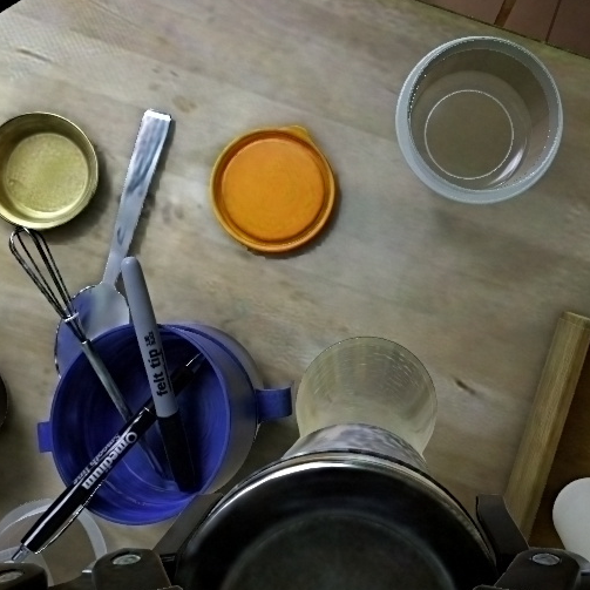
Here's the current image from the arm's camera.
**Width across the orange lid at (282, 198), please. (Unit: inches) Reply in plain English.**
Close to 3.1 inches.

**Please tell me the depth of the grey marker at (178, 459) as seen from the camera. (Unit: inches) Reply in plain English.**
It's roughly 15.5 inches from the lens.

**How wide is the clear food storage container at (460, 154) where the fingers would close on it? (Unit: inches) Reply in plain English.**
3.7 inches

